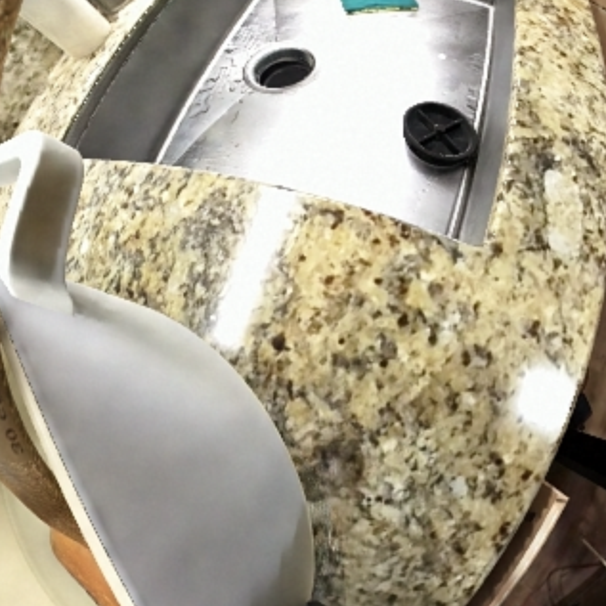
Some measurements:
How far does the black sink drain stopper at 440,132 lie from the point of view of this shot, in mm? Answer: 342
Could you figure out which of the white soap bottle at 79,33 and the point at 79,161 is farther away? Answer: white soap bottle at 79,33
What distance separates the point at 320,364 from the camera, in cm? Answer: 20.0
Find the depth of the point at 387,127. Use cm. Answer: 38.1
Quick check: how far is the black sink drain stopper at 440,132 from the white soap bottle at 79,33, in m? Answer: 0.416
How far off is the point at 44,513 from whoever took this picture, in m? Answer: 0.068
